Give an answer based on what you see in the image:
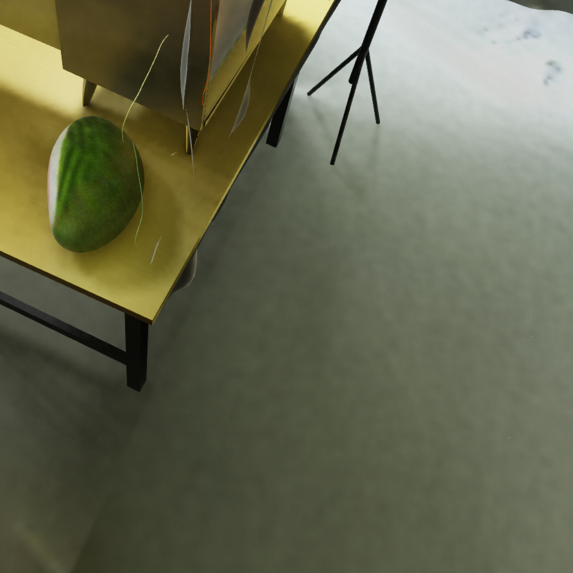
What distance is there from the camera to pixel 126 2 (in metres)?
1.246

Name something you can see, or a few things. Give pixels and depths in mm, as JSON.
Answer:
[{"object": "watermelon slice", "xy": [85, 185], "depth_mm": 1344}]

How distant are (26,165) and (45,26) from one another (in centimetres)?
28.5

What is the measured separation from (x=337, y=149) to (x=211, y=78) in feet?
3.912

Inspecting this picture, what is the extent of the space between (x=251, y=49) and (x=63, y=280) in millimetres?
640

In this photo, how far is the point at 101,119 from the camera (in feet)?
4.777

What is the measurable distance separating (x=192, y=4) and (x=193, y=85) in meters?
0.195

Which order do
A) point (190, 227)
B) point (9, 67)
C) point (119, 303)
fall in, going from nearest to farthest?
point (119, 303) < point (190, 227) < point (9, 67)

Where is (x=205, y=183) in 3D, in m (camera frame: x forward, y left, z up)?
(1.557, 0.176, 0.223)

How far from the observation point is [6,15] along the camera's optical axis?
1.440 meters

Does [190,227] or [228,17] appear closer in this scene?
[228,17]

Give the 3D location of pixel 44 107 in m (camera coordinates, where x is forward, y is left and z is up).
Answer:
(1.568, 0.531, 0.393)

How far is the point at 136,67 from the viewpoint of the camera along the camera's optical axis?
4.524 feet

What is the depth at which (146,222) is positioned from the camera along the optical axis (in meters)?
1.490

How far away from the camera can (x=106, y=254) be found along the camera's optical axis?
1443 mm

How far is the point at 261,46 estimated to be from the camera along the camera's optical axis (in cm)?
175.9

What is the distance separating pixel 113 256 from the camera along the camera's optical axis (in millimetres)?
1443

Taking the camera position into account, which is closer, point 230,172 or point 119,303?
point 119,303
